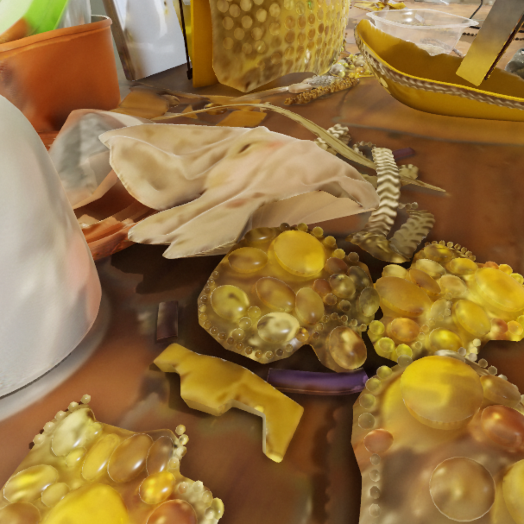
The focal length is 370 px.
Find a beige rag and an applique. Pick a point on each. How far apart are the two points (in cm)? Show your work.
Beige rag: pixel (239, 173), depth ~ 20.8 cm
Applique: pixel (273, 308), depth ~ 15.7 cm
Gap in the image plane ~ 6.9 cm
Depth gap = 20.8 - 15.7 = 5.1 cm
Distance = sqrt(gap in the image plane**2 + depth gap**2) = sqrt(6.9**2 + 5.1**2) = 8.6 cm
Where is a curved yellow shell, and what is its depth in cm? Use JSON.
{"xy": [413, 86], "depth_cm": 30.6}
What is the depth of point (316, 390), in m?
0.141
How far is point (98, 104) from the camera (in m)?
0.303
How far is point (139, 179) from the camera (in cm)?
20.4
